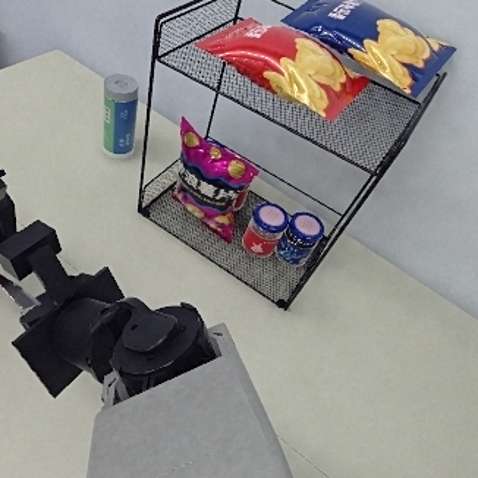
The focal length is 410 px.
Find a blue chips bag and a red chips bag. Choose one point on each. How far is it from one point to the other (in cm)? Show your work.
Blue chips bag: pixel (405, 44), depth: about 48.1 cm
Red chips bag: pixel (270, 54), depth: about 45.0 cm
Difference in the image plane: about 16.5 cm
Depth difference = 48.1 - 45.0 = 3.1 cm
Distance = sqrt(difference in the image plane^2 + depth difference^2) = sqrt(16.5^2 + 3.1^2) = 16.8 cm
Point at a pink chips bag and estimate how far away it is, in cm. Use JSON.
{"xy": [198, 191], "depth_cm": 63.5}
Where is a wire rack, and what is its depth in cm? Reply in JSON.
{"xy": [395, 154], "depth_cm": 40.0}
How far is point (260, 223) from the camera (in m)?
0.649
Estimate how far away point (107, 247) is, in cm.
67.3
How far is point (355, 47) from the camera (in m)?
0.482
